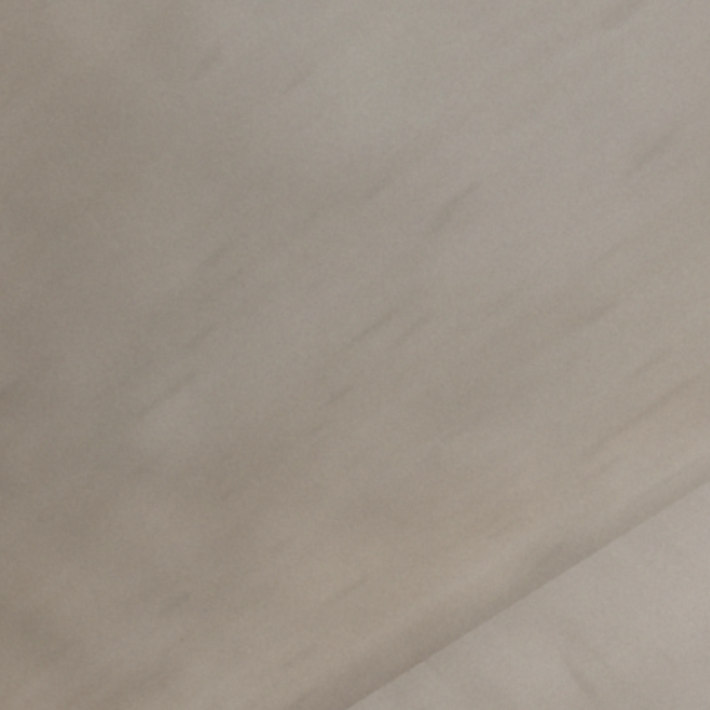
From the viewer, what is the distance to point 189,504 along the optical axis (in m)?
0.199

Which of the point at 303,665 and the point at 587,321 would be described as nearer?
the point at 587,321

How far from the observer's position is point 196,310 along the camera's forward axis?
0.608 ft

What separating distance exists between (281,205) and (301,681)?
0.303 ft

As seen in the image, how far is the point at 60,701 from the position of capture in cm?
21.4

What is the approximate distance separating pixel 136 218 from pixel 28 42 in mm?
31

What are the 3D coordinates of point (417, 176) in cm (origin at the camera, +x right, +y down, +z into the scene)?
(1.0, -2.8, 17.7)

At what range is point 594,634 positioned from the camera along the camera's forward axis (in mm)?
208

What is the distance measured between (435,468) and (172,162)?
0.226 feet

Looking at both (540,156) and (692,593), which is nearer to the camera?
(540,156)

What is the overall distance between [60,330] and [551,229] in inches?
3.26

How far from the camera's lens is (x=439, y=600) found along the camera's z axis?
0.674ft

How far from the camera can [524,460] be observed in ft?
0.639

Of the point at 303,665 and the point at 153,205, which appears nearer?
the point at 153,205

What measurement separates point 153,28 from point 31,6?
0.059 ft

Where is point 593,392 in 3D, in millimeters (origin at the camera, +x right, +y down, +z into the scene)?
(41, 6, 190)

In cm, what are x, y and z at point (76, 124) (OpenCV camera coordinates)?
(-4.3, -3.6, 17.4)

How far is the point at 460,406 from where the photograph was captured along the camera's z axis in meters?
0.191

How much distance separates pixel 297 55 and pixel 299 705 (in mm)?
121

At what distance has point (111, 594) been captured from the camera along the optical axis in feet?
0.674

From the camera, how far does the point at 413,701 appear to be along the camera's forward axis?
214mm
